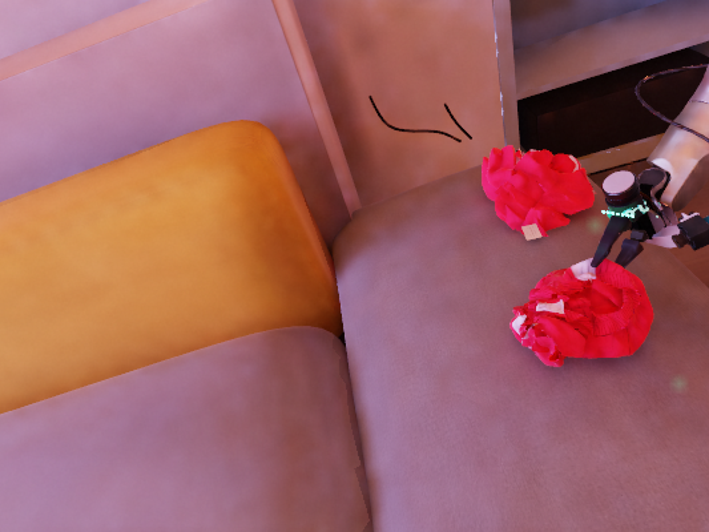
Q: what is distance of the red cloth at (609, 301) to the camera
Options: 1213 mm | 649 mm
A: 649 mm
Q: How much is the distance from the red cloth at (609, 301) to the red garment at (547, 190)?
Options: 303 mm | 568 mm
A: 303 mm
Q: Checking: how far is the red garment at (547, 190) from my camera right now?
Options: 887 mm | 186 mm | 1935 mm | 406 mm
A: 887 mm
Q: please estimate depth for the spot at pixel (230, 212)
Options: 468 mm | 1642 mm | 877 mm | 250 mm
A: 877 mm
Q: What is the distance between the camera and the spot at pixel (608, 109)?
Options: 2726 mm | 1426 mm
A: 1426 mm
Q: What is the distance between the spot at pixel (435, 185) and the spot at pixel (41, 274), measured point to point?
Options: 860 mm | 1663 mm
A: 860 mm
